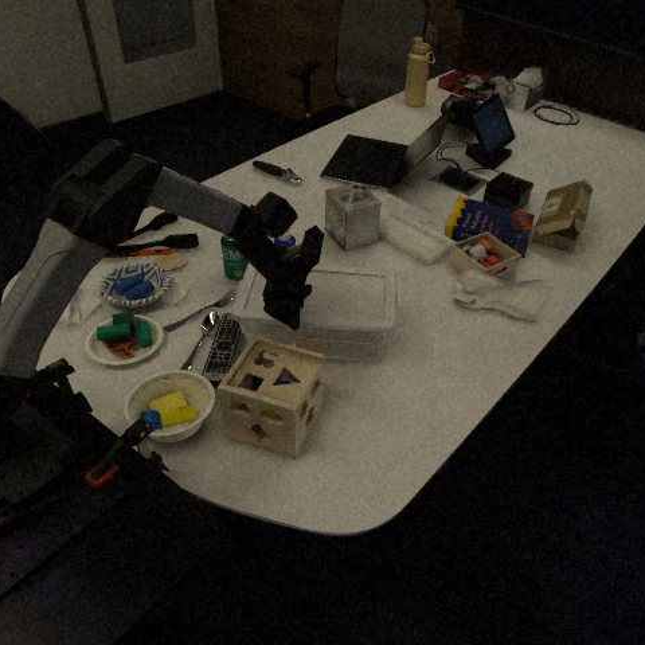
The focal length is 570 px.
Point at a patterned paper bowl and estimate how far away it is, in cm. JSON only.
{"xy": [163, 282], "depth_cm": 133.7}
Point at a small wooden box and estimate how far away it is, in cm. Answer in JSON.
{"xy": [505, 254], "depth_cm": 156.5}
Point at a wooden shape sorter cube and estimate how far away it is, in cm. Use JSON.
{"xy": [303, 370], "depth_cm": 103.6}
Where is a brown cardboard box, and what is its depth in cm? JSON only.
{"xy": [569, 208], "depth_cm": 166.9}
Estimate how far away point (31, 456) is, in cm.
77.7
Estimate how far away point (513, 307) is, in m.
1.444
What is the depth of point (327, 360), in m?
1.241
